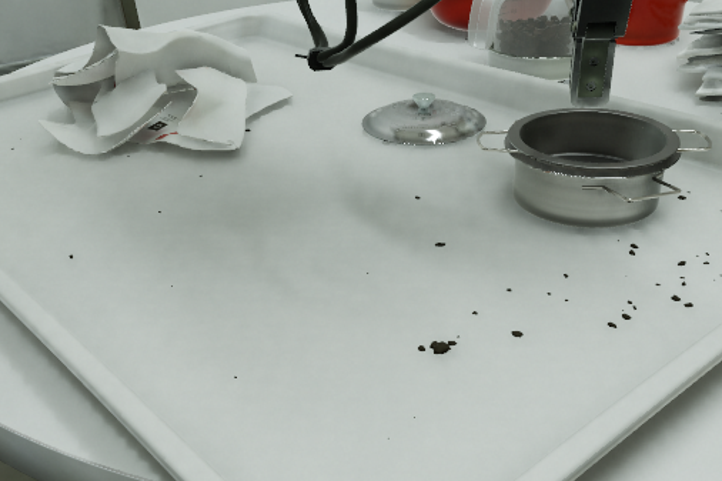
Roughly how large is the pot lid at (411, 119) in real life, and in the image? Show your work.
True span ≈ 9.6 cm
Edge pixels: (362, 119), (486, 119)
Apparent span = 486 - 362 = 124 px
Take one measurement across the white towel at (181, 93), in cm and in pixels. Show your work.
True span ≈ 20.3 cm
Edge pixels: (52, 87), (285, 99)
Apparent span = √((285 - 52)² + (99 - 87)²) = 233 px
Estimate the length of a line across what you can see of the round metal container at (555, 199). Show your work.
True span ≈ 9.8 cm
Edge pixels: (512, 190), (682, 190)
Apparent span = 682 - 512 = 170 px
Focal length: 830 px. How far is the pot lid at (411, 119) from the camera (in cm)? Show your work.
Distance = focal length · true span / apparent span = 830 · 9.6 / 124 = 64.3 cm
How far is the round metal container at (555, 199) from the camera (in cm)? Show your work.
Distance = focal length · true span / apparent span = 830 · 9.8 / 170 = 47.8 cm
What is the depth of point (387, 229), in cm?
51.1
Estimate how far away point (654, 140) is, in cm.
51.5
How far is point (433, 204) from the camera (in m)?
0.54
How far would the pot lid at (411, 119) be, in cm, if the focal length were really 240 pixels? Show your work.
Distance = focal length · true span / apparent span = 240 · 9.6 / 124 = 18.6 cm
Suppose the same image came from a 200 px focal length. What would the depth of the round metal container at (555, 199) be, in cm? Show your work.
Distance = focal length · true span / apparent span = 200 · 9.8 / 170 = 11.5 cm
